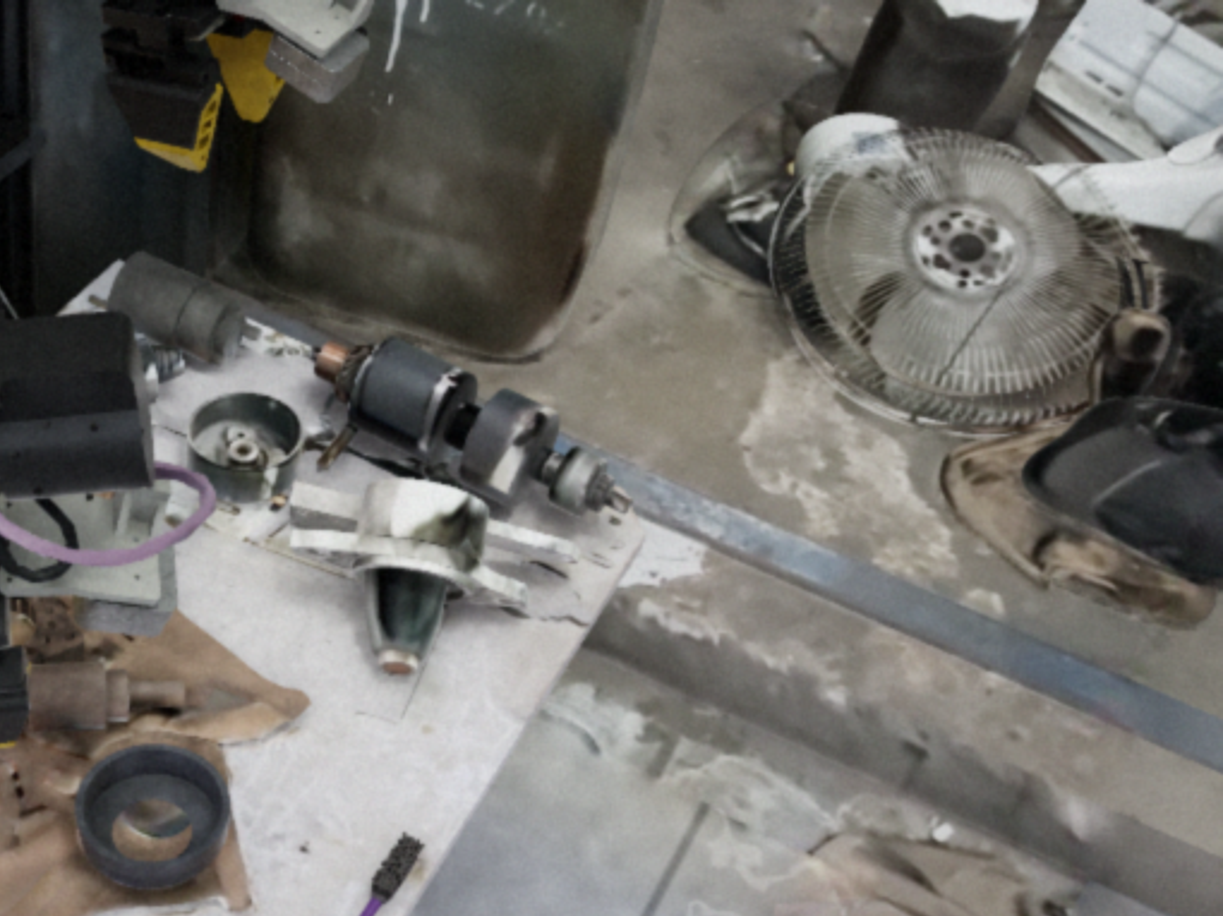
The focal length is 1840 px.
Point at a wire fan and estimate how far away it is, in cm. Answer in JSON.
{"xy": [934, 250], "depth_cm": 184.3}
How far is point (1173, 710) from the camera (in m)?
1.61
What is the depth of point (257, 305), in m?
1.80
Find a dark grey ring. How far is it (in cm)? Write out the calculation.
Location: (171, 766)
Opposite edges: (74, 816), (229, 816)
Span in the image = 229 − 74 = 155 px
Actual span ≈ 7.6 cm
Distance from the camera = focal length × actual span / span in the image = 1840 × 7.6 / 155 = 90.2 cm
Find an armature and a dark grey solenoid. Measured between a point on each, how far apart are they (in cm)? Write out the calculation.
Armature: pixel (61, 706), depth ≈ 94.9 cm
Dark grey solenoid: pixel (207, 332), depth ≈ 115.0 cm
Gap across the image ≈ 22.5 cm
Depth gap = 115.0 − 94.9 = 20.1 cm
Straight-line distance = √(gap across the image² + depth gap²) = √(22.5² + 20.1²) = 30.2 cm
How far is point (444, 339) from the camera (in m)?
1.78
